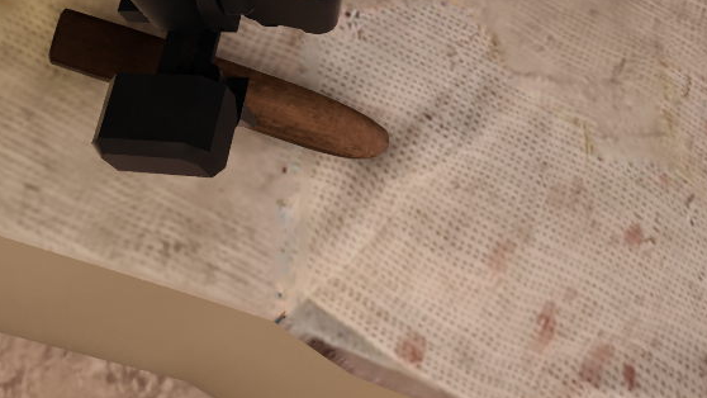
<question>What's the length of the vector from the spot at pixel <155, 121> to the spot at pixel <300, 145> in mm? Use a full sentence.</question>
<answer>From the spot at pixel <155, 121> to the spot at pixel <300, 145> it is 170 mm.</answer>
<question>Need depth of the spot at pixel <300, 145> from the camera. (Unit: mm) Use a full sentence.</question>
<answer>The distance between the lens and the spot at pixel <300, 145> is 532 mm.</answer>
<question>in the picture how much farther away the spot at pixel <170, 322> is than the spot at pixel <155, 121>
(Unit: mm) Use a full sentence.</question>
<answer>The distance from the camera to the spot at pixel <170, 322> minus the distance to the spot at pixel <155, 121> comes out to 227 mm.</answer>
